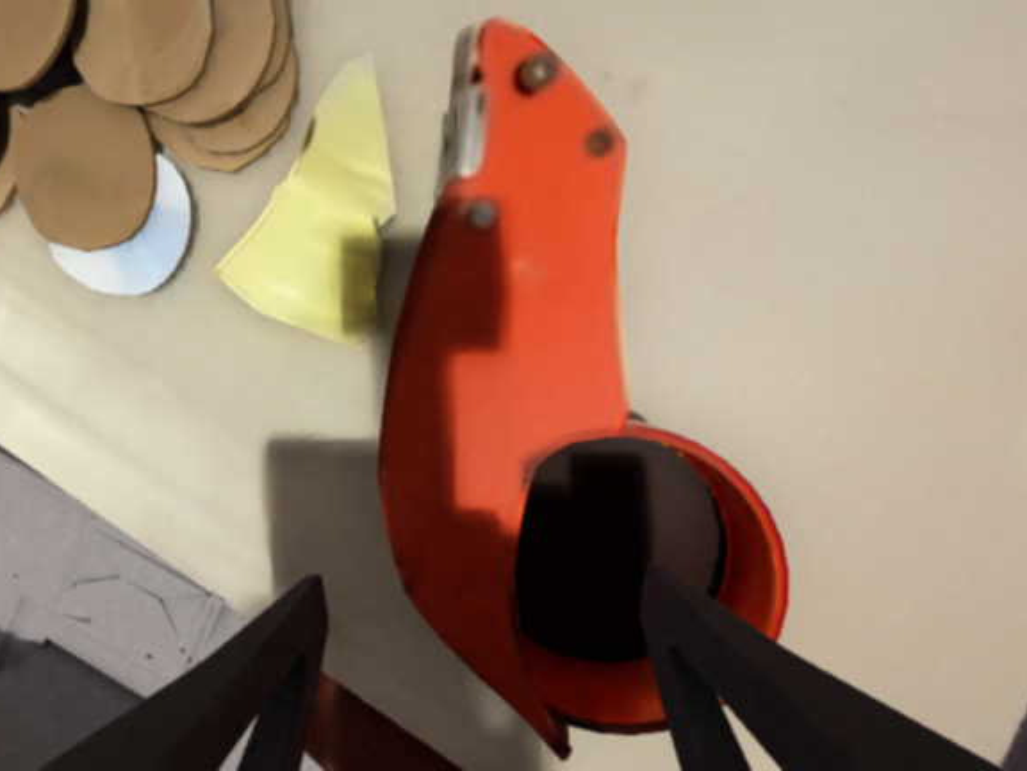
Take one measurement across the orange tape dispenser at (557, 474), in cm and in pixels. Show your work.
True span ≈ 14.1 cm
Edge pixels: (440, 175), (658, 731)
Apparent span = √((658 − 440)² + (731 − 175)²) = 597 px
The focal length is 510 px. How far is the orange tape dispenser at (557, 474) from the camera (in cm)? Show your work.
Distance from the camera = focal length × true span ÷ apparent span = 510 × 14.1 ÷ 597 = 12.0 cm
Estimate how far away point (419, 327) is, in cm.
11.6
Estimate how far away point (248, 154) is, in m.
0.17
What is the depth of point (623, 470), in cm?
14.2
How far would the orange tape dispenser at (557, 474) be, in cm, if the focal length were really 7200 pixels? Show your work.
Distance from the camera = focal length × true span ÷ apparent span = 7200 × 14.1 ÷ 597 = 170.1 cm
